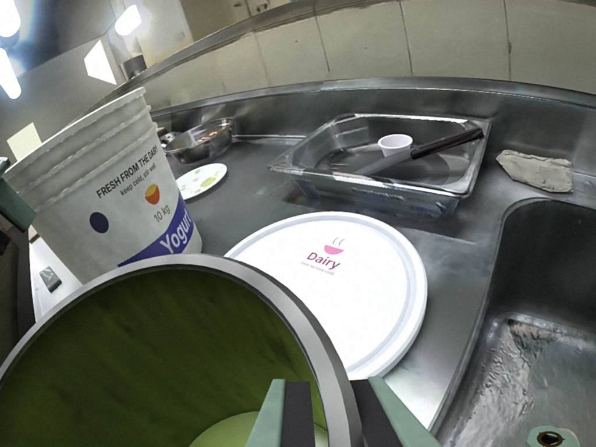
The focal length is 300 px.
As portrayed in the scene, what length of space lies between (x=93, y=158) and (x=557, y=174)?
651 millimetres

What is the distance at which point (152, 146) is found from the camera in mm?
357

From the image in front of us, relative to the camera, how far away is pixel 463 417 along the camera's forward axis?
0.364 m

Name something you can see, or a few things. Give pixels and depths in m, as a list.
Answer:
- small white plate (208, 177): 0.714 m
- knife (412, 151): 0.451 m
- steel bowl (181, 144): 0.890 m

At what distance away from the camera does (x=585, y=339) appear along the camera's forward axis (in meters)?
0.359

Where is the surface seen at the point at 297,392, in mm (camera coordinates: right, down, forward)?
(0, 51, 80)

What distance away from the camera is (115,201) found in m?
0.308

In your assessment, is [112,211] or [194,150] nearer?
[112,211]

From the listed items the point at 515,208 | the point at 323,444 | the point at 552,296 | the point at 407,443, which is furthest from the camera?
the point at 552,296

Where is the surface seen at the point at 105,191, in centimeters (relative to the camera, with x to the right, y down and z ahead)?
(-22.1, -3.7, 29.4)

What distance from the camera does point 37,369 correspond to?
0.115 metres

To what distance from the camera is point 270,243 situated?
417 mm

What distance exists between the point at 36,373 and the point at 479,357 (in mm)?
592

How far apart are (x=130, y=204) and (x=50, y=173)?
0.354 ft

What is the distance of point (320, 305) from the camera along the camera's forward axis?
308mm

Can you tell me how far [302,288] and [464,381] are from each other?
1.101 feet

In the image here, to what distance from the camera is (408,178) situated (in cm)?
48.2

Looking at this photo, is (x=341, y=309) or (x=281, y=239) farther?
(x=281, y=239)
